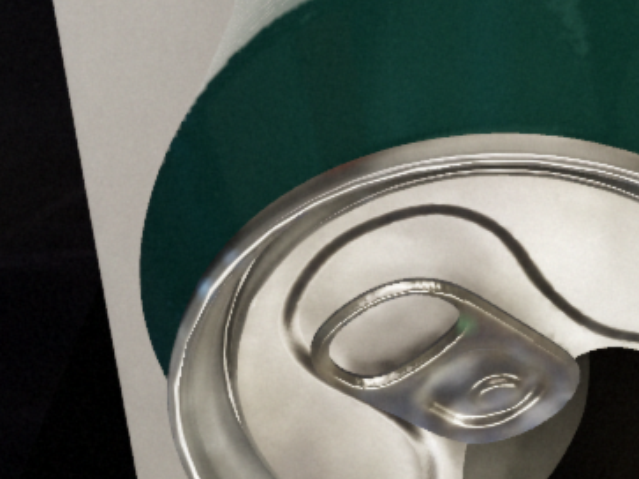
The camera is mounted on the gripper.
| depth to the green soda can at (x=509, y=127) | 0.10 m |
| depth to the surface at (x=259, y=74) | 0.11 m |
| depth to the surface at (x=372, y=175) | 0.10 m |
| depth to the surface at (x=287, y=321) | 0.11 m |
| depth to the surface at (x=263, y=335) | 0.11 m |
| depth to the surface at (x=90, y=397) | 0.73 m |
